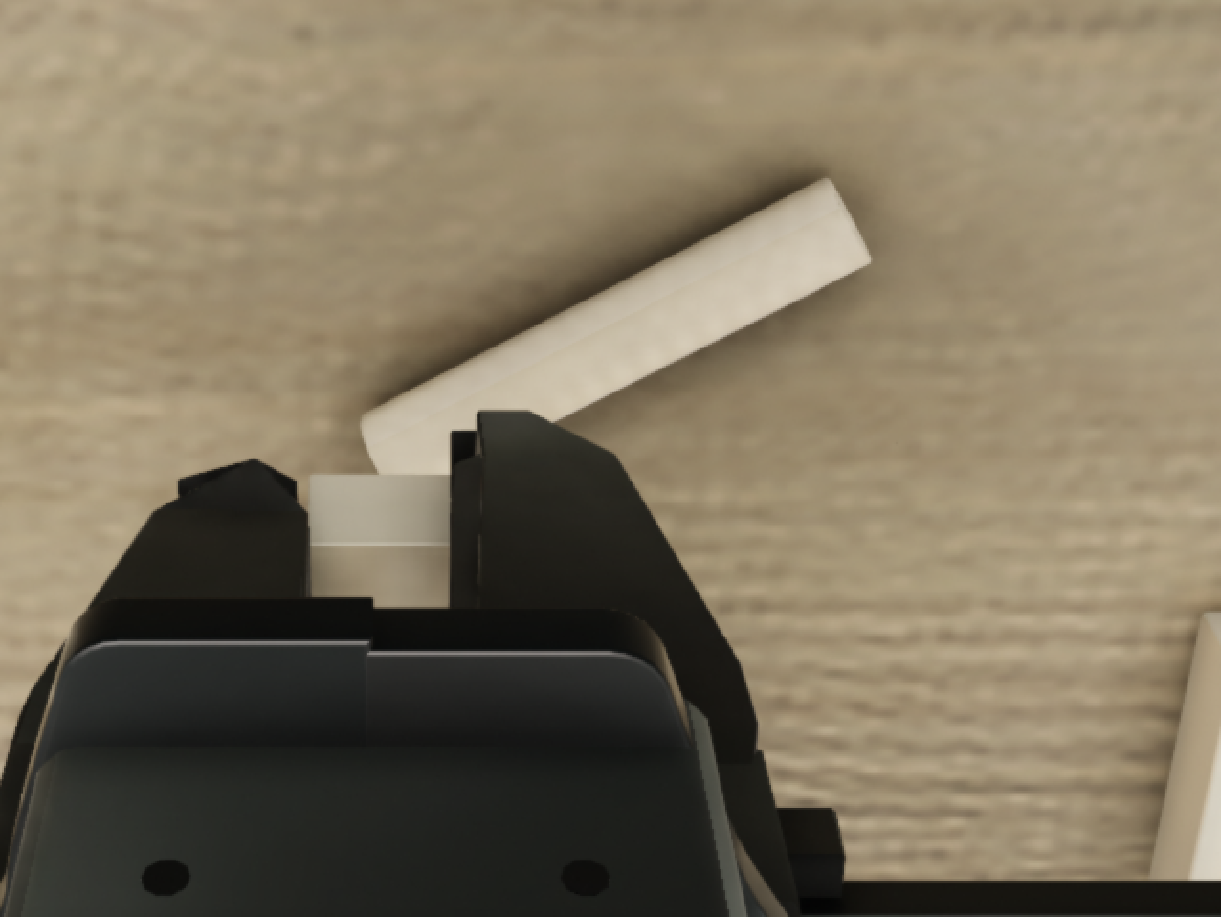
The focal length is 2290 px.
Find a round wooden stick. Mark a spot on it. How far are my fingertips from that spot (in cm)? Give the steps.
Where the fingertips would meet: at (381, 599), depth ≈ 16.9 cm
Round wooden stick: at (768, 272), depth ≈ 20.2 cm
Ahead = object depth − fingertip depth = 20.2 − 16.9 = 3.3 cm
Right of the fingertips ≈ 3.4 cm
Down from the fingertips ≈ -2.3 cm
Straight-line distance = √(ahead² + right² + down²) = √(3.3² + 3.4² + (-2.3)²) = 5.3 cm
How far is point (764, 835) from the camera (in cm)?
12.3
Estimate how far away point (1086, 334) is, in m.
0.215
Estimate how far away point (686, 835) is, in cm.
8.9
